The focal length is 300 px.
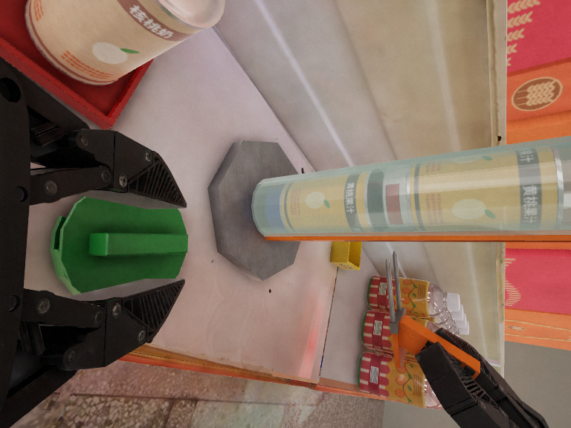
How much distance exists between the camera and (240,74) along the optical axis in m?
0.347

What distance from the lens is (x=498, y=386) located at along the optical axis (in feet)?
0.871

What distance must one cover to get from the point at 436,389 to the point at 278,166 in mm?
275

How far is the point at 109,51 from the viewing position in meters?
0.172

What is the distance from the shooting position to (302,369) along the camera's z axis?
1.404 ft

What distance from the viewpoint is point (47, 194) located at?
0.299 feet

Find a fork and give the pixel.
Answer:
[402,334]

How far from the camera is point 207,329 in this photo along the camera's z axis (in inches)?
11.42

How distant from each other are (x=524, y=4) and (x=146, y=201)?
1.305 ft

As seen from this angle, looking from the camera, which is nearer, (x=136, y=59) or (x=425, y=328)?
(x=136, y=59)

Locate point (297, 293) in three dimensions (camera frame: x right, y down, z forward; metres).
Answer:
(0.016, 0.112, 0.424)

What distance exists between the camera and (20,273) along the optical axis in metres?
0.067

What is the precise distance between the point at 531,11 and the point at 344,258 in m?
0.372

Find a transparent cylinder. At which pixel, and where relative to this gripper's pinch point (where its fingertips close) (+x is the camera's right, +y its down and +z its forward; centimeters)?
(413, 197), offset (17.6, -3.2, 4.1)

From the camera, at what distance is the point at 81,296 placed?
0.419 ft

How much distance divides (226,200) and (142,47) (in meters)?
0.152

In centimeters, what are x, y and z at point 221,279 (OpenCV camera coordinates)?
(-6.6, 6.7, 30.7)

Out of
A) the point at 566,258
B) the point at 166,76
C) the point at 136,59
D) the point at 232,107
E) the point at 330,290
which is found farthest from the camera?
the point at 566,258

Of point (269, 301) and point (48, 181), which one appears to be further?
point (269, 301)
